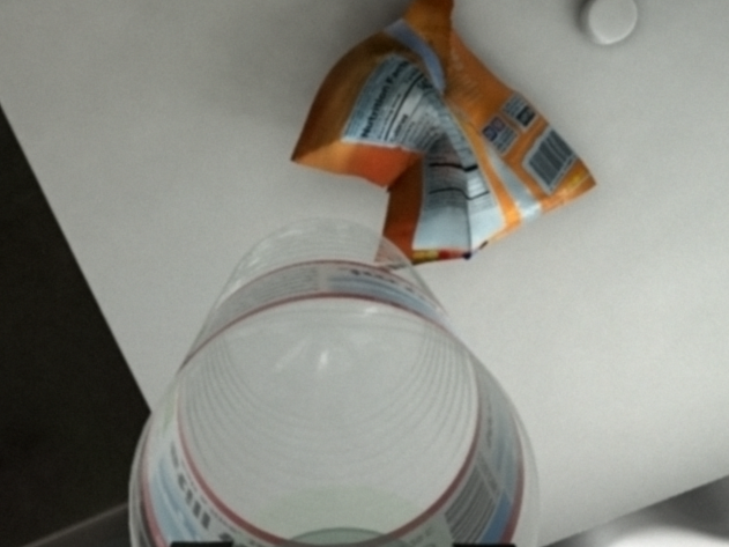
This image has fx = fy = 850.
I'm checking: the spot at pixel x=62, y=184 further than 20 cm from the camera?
Yes
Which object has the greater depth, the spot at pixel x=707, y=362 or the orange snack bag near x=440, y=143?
spot at pixel x=707, y=362
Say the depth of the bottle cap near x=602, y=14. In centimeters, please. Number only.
46.7
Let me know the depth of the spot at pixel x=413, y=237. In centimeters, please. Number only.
44.0
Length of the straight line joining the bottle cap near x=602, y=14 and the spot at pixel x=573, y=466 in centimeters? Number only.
26.2
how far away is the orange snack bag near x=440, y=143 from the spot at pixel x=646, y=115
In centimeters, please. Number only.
13.4
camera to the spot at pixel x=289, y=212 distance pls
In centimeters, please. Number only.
48.5
